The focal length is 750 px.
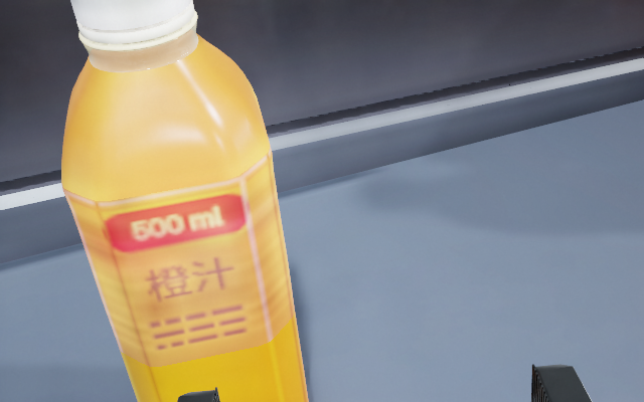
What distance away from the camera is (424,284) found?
0.389 m

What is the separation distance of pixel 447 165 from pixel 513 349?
0.157 meters

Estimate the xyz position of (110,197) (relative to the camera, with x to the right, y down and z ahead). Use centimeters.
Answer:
(-5.9, -0.1, 20.9)

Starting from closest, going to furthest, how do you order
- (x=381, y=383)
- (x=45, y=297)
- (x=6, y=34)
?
(x=381, y=383) < (x=6, y=34) < (x=45, y=297)

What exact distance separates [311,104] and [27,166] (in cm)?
16.0

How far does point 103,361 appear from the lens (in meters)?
0.365

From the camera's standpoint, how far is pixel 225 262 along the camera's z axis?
229 mm

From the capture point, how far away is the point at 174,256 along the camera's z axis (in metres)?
0.224

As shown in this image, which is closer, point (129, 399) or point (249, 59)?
point (129, 399)

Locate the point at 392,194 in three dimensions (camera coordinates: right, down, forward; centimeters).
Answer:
(4.3, -0.4, 45.5)

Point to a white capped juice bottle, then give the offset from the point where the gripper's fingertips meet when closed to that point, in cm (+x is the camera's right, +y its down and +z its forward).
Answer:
(177, 168), offset (-5.2, -5.4, 3.4)

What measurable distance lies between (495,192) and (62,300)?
253 millimetres

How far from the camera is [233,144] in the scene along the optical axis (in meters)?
0.212

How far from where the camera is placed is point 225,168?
0.212 meters

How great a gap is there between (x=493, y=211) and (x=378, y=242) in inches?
2.78

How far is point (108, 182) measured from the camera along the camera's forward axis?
0.679 ft

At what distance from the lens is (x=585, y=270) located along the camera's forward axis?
387 mm

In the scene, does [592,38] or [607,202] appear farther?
[592,38]
